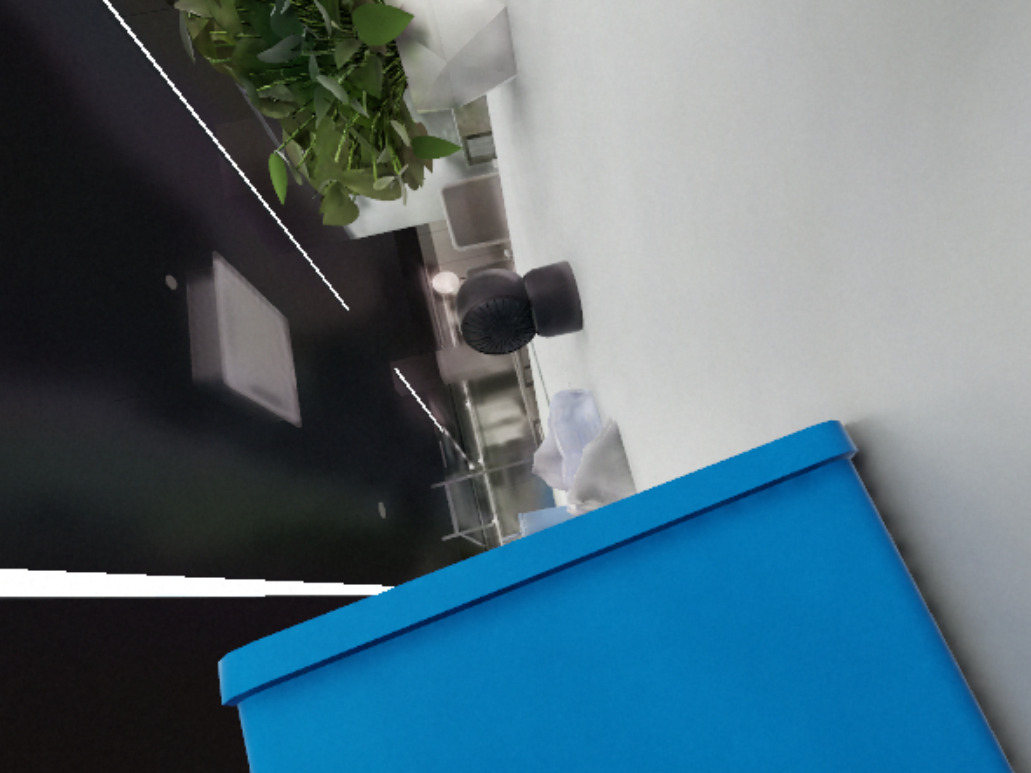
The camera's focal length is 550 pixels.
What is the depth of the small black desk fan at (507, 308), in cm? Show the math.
Real span ≈ 13.4 cm
Edges: (457, 319), (578, 295)
Span in the image = √((578 - 457)² + (319 - 295)²) = 123 px
Depth = focal length × real span / span in the image = 550 × 13.4 / 123 = 59.9 cm
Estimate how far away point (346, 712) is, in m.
0.128
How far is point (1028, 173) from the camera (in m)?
0.093
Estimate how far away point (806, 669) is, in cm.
13.4
